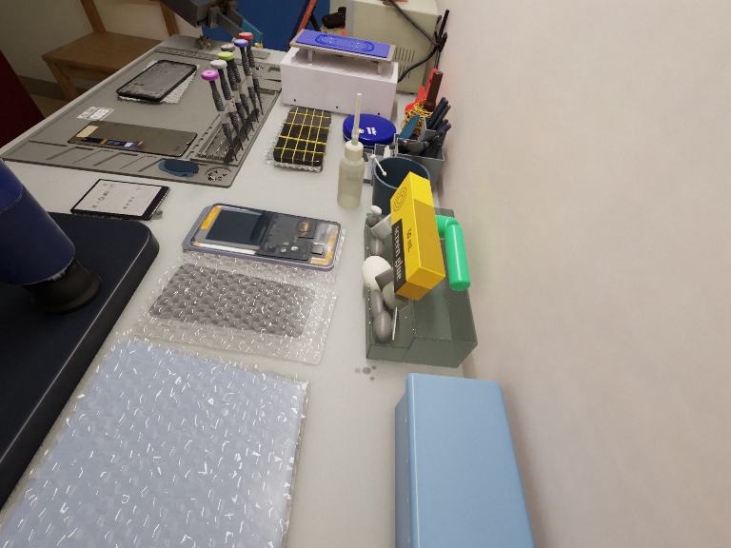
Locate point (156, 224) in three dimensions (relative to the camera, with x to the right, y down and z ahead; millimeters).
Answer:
(-252, -60, 384)

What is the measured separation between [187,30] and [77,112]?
1489 mm

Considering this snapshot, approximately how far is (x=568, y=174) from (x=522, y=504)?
0.665 ft

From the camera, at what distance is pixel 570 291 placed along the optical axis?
0.185m

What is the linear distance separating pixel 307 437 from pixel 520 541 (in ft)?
0.518

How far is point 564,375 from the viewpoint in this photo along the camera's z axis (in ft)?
0.597

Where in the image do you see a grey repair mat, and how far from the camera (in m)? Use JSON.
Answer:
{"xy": [208, 124], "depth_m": 0.529}

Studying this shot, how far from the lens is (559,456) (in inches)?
7.04

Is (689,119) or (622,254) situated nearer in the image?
(689,119)

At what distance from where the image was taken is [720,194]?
11.5 centimetres

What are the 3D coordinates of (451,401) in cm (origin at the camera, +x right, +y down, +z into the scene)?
(6.0, 8.9, 22.2)

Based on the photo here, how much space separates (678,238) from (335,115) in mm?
593

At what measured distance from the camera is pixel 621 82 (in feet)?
0.548

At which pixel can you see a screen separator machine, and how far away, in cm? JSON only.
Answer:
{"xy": [322, 73], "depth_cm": 56.0}

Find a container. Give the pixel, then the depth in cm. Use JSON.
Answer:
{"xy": [413, 291], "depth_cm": 28.1}

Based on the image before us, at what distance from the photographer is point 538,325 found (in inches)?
8.34

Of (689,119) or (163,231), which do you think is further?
(163,231)

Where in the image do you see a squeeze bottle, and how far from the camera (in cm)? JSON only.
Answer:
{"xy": [349, 187], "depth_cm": 41.2}

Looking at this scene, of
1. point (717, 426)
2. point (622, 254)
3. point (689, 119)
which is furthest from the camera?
point (622, 254)

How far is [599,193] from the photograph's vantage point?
0.567ft

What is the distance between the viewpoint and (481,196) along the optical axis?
33.5 cm
